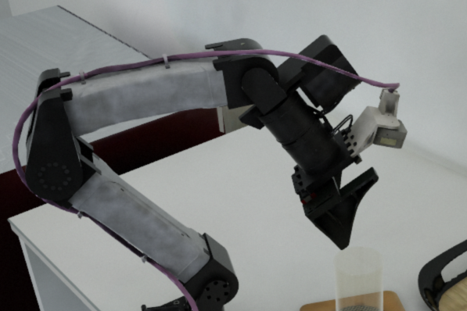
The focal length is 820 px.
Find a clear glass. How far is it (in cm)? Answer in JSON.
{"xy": [357, 287], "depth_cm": 110.1}
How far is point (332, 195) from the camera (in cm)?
101.1
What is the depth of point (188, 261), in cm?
105.7
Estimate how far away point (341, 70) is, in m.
0.913
